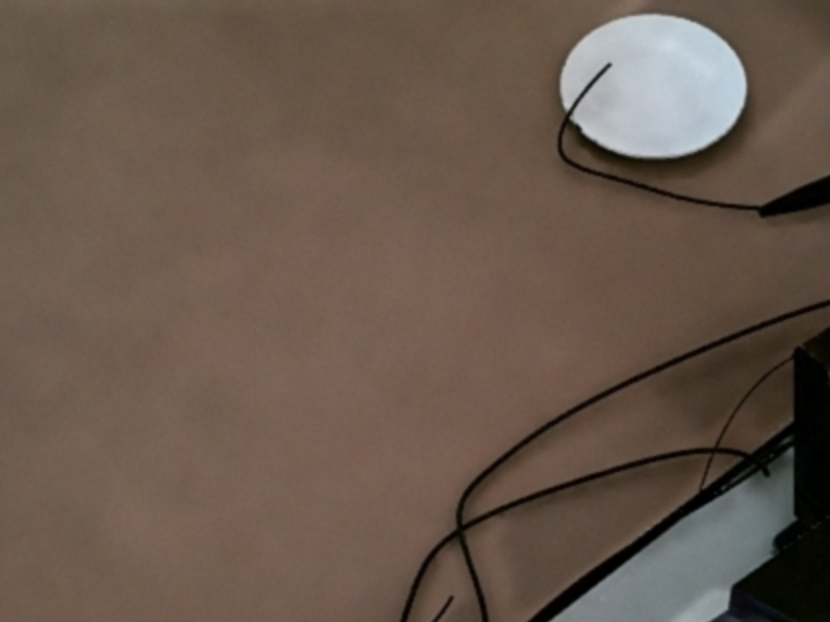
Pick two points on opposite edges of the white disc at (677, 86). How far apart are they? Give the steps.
Real size ≈ 13.9 cm
Opposite edges: (560, 86), (745, 86)
Size in the image = 745 - 560 = 185 px
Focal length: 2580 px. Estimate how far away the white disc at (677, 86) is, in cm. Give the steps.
Depth = focal length * real size / size in the image = 2580 * 13.9 / 185 = 193.8 cm
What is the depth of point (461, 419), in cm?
181.2
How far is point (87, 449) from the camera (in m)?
1.81
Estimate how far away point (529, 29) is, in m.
2.00
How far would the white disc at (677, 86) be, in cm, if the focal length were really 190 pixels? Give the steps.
Depth = focal length * real size / size in the image = 190 * 13.9 / 185 = 14.3 cm
